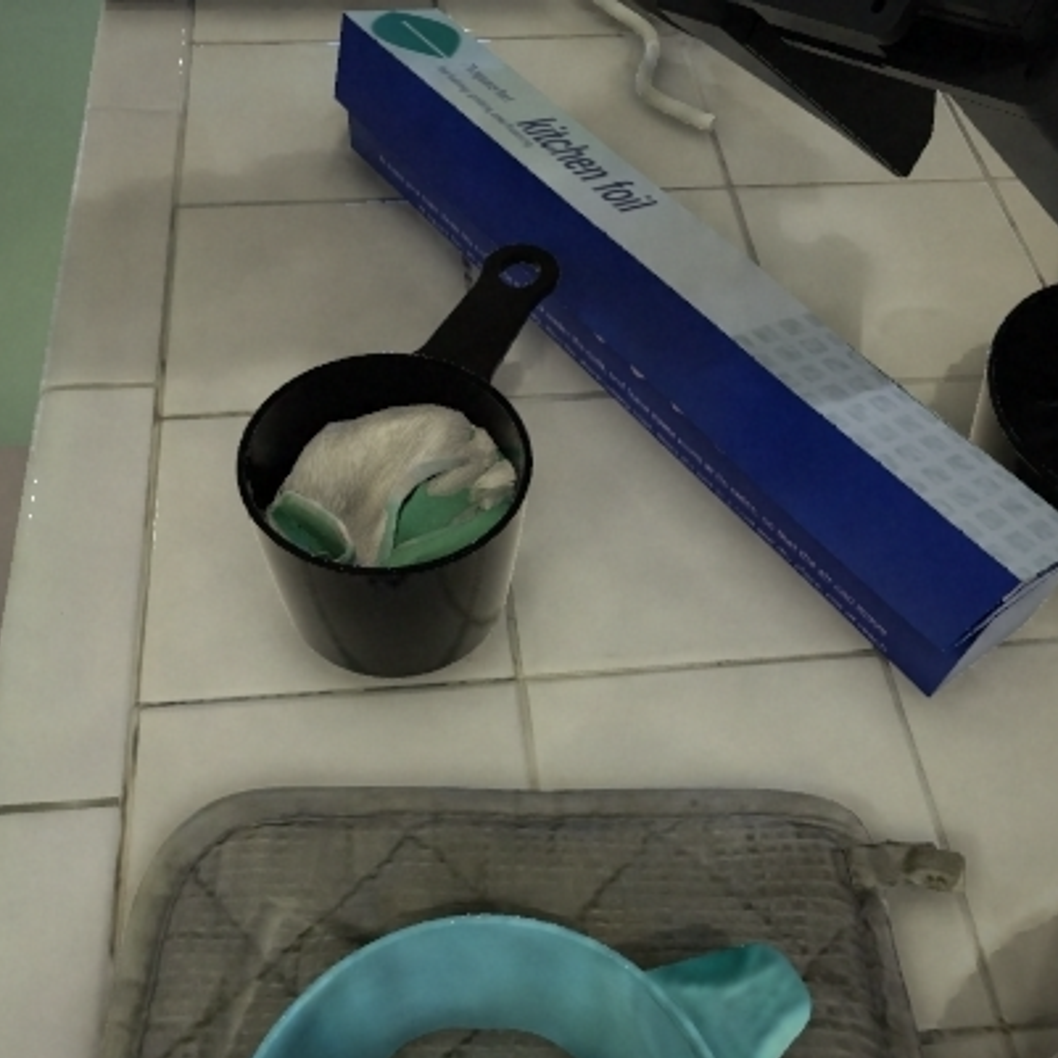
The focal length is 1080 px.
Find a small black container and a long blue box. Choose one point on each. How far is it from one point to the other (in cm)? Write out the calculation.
Small black container: at (463, 594), depth ≈ 28.4 cm
Long blue box: at (953, 539), depth ≈ 28.5 cm
Difference across the image ≈ 13.0 cm
Depth difference = 28.5 − 28.4 = 0.1 cm
Straight-line distance = √(difference across the image² + depth difference²) = √(13.0² + 0.1²) = 13.0 cm
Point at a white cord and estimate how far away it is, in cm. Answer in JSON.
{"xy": [668, 106], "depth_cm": 46.6}
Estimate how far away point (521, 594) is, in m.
0.34
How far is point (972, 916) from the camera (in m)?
0.29
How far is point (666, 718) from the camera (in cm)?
31.8
